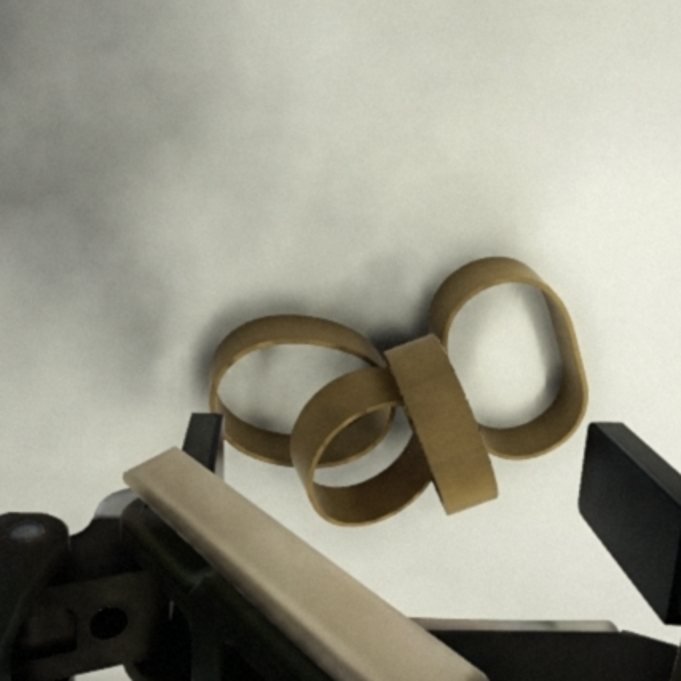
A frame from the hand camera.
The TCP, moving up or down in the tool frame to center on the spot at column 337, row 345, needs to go 19 millimetres up.
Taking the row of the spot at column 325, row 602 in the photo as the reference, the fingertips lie above it.
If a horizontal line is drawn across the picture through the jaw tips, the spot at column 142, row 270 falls above it.
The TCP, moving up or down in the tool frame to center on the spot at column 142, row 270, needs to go 36 millimetres up.
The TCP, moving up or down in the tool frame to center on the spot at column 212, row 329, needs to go 20 millimetres up.
